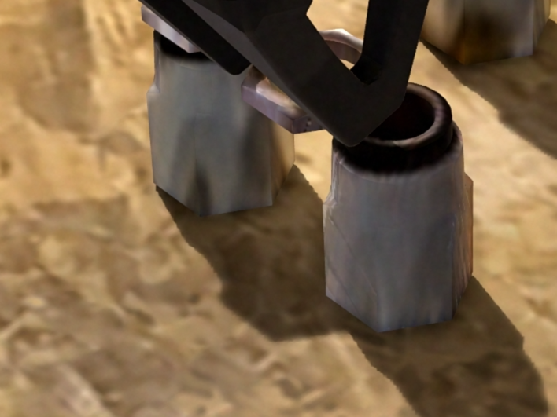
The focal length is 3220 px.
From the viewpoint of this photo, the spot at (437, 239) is 61.8cm away.
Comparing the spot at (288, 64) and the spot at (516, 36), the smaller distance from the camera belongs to the spot at (288, 64).
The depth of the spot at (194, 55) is 63.7cm.
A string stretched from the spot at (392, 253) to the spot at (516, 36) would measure 9.1cm.
